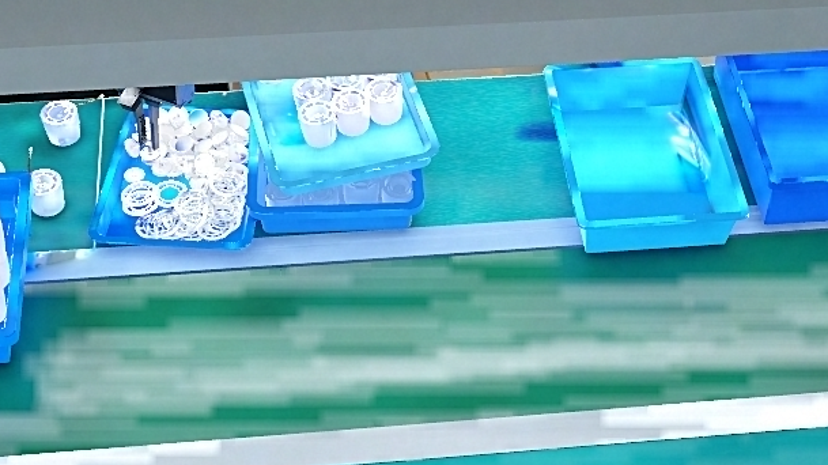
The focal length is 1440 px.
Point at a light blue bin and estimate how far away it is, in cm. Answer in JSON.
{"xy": [642, 121], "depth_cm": 246.9}
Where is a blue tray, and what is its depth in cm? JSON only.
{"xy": [257, 178], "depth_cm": 225.7}
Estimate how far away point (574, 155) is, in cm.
241.0
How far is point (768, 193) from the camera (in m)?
2.28
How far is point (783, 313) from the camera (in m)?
2.22
